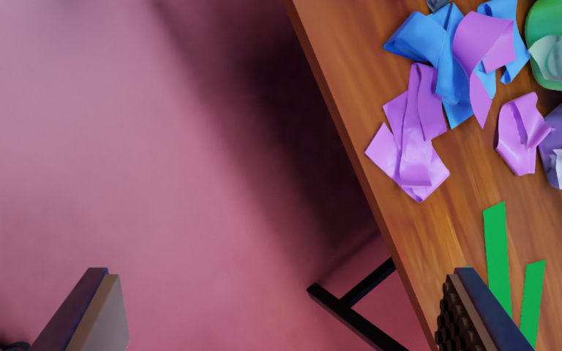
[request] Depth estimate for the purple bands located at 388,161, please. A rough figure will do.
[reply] around 69 cm
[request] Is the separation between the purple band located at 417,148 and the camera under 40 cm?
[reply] nope
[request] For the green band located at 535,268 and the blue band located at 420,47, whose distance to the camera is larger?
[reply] the green band
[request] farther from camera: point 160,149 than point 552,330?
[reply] yep
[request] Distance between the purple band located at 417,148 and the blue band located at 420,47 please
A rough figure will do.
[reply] around 14 cm
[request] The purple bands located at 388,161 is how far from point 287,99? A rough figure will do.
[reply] around 76 cm
